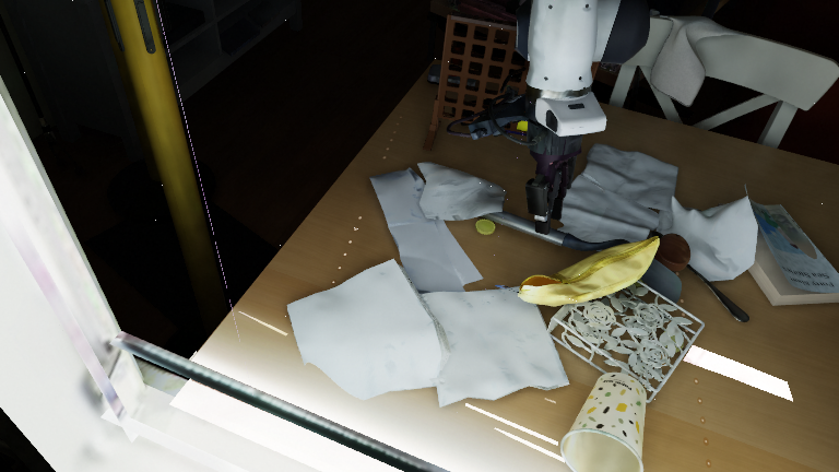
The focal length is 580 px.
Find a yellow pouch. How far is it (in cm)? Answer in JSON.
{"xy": [624, 259], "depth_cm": 79.2}
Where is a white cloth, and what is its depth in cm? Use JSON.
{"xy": [671, 77], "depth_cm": 119.6}
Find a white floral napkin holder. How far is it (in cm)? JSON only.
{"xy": [602, 326], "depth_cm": 77.2}
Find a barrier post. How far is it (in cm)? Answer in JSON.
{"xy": [154, 75], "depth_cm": 94.4}
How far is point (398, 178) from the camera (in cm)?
100.2
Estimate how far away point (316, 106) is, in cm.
249.8
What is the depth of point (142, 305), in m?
1.686
